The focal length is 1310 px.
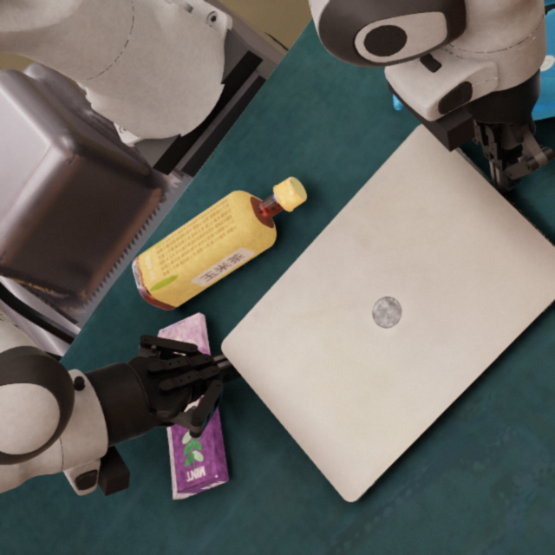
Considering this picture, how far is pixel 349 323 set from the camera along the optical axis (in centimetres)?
124.5

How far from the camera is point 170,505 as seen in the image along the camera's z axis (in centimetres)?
136.4

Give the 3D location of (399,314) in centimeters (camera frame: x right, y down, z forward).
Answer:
(11.3, 3.4, 122.3)

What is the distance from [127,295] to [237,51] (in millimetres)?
298

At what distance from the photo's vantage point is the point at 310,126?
1.39 metres

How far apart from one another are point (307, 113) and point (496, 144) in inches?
12.03

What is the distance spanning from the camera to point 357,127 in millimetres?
1350

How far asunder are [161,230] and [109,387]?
28.6 cm

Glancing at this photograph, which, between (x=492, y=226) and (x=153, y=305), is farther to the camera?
(x=153, y=305)

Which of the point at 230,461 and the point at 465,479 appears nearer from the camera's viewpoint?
the point at 465,479

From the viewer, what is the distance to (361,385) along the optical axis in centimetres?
123.2

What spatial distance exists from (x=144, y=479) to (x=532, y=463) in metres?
0.44

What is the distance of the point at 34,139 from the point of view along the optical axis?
62.68 inches

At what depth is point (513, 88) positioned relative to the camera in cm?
106.6

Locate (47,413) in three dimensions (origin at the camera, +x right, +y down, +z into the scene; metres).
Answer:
(-0.189, 0.112, 1.079)

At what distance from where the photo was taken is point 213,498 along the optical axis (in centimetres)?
133.4

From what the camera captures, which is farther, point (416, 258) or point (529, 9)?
point (416, 258)
